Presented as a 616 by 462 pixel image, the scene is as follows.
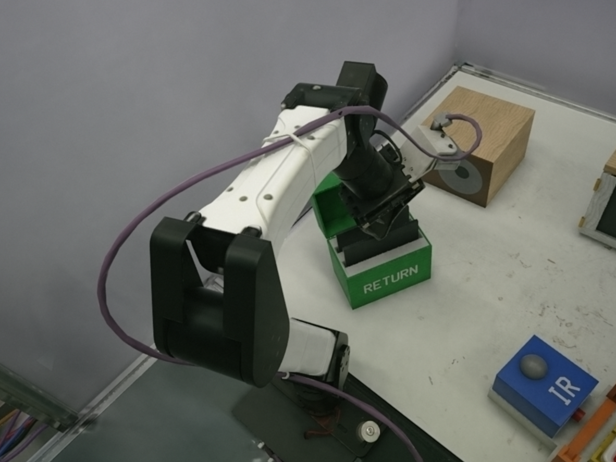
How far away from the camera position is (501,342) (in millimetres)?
737

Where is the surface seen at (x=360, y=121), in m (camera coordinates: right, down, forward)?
(0.053, -0.109, 0.500)

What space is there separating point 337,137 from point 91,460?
0.606m

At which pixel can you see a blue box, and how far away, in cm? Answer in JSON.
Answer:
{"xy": [557, 394], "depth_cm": 60.5}

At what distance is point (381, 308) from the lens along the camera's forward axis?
804mm

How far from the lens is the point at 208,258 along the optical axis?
401mm

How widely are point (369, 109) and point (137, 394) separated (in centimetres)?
57.8

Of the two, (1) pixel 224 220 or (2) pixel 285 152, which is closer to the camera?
(1) pixel 224 220

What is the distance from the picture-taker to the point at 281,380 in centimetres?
74.9

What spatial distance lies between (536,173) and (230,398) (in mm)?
668

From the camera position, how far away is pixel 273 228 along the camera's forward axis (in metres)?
0.390

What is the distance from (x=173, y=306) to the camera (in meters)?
0.380

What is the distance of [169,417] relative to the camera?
2.468 ft

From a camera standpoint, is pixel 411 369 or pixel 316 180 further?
pixel 411 369

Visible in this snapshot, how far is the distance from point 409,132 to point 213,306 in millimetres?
761

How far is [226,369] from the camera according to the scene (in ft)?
1.246

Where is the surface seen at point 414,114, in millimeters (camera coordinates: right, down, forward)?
(227, -249, 1075)

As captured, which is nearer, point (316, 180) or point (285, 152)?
point (285, 152)
